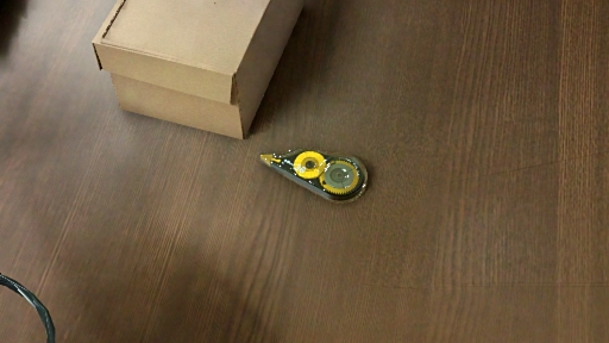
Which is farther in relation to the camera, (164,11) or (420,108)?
(420,108)

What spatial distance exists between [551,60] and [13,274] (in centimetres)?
56.0

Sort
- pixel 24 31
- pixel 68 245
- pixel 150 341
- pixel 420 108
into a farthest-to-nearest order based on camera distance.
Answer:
1. pixel 24 31
2. pixel 420 108
3. pixel 68 245
4. pixel 150 341

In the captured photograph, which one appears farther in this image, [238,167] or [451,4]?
[451,4]

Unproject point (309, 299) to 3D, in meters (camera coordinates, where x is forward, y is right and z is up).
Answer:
(0.747, 0.005, -0.109)

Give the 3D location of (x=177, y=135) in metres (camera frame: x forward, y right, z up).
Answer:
(0.848, -0.123, 0.035)

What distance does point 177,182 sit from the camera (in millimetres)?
817

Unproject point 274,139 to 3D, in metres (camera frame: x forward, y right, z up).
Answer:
(0.842, -0.029, 0.030)

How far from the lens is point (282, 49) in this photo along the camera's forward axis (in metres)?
0.90

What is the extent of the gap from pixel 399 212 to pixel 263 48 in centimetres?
20.0

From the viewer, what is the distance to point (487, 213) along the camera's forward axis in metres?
0.79

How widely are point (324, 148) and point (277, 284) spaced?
0.490 feet

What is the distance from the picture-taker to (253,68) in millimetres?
810

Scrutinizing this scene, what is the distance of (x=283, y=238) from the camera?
2.562 feet

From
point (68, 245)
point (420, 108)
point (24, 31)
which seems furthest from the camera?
point (24, 31)

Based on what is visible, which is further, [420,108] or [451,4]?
[451,4]

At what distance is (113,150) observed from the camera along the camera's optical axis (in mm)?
839

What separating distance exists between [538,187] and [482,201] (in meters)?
0.06

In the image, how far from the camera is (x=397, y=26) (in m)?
0.92

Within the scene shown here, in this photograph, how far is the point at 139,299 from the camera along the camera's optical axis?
751mm

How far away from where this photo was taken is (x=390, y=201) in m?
0.80

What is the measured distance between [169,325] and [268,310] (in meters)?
0.08

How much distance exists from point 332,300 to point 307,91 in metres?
0.23
